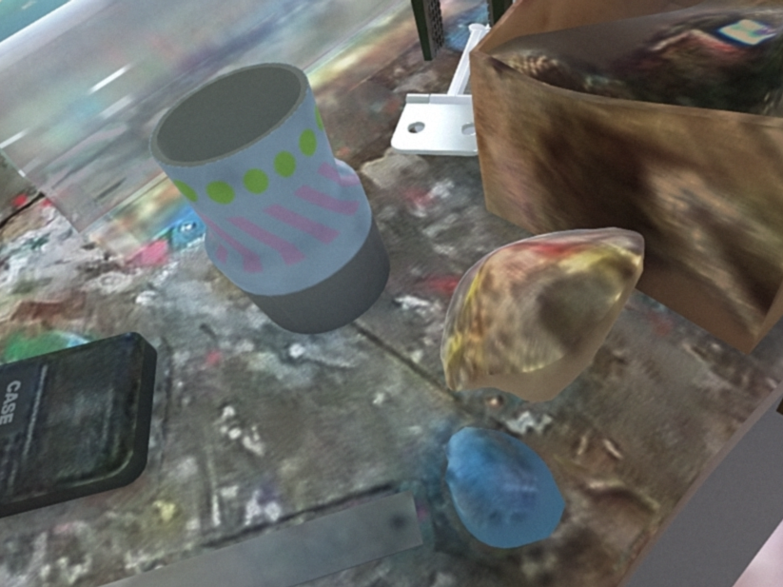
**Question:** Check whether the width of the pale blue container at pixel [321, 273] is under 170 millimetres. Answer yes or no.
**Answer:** Yes

